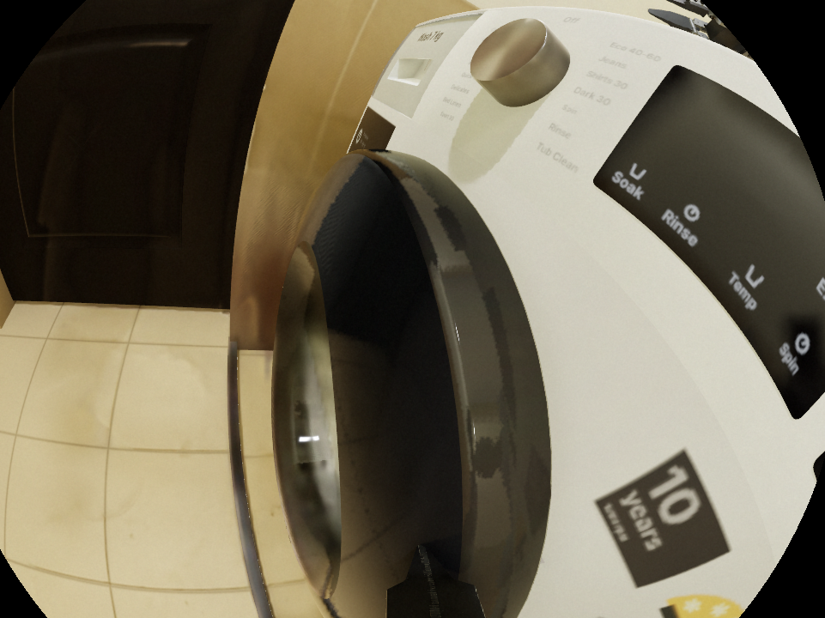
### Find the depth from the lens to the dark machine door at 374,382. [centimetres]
12

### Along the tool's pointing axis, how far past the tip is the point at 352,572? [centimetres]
4

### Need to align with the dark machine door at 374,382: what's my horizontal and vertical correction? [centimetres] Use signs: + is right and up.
(-2, 6)

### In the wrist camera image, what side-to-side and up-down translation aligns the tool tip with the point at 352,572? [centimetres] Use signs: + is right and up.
(-3, -5)

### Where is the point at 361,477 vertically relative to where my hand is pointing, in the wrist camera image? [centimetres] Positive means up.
2

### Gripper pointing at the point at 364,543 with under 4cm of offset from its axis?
Yep

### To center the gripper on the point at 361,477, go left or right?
left

